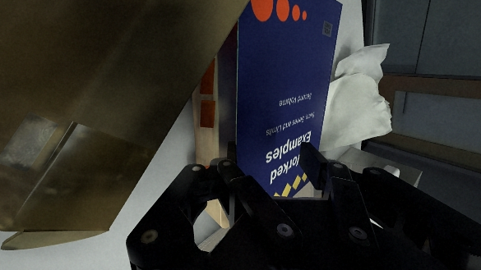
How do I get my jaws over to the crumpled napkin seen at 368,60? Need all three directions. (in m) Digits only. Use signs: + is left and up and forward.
-0.192, 0.075, 0.176
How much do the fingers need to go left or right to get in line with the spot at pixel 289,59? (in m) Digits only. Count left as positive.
-0.021
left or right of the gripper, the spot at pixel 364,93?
right
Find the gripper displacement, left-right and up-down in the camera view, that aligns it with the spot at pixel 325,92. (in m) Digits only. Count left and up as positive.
-0.093, 0.035
